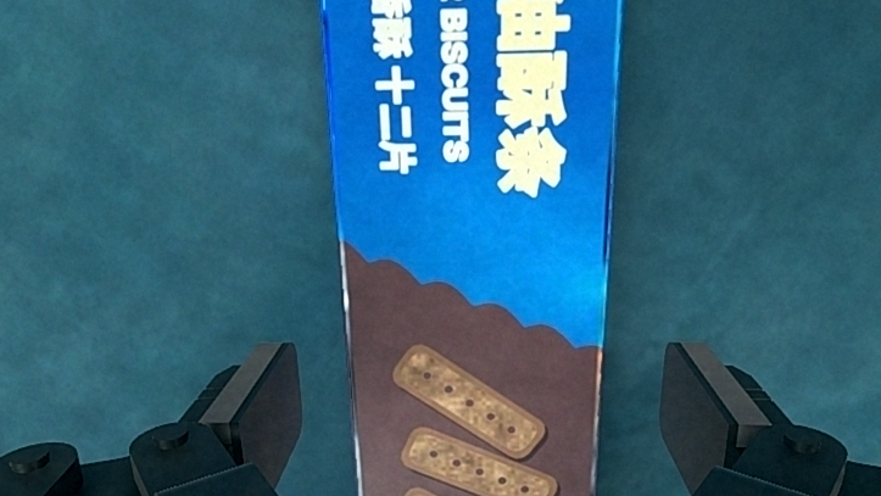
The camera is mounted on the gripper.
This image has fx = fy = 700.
Shift the hand to face the spot at (813, 288): how much over and up or down? No need to be exact.

4 inches to the right and 0 inches up

Shift the hand to face the spot at (307, 38): how much over and up or down? No need to be exact.

2 inches to the left and 3 inches up

Give me the range from the camera to the spot at (307, 38). No need to be exact.

Approximately 7 inches

Is the spot at (813, 288) beyond where the jaws end up after a 0.89 inches advance along their pointing direction?

Yes

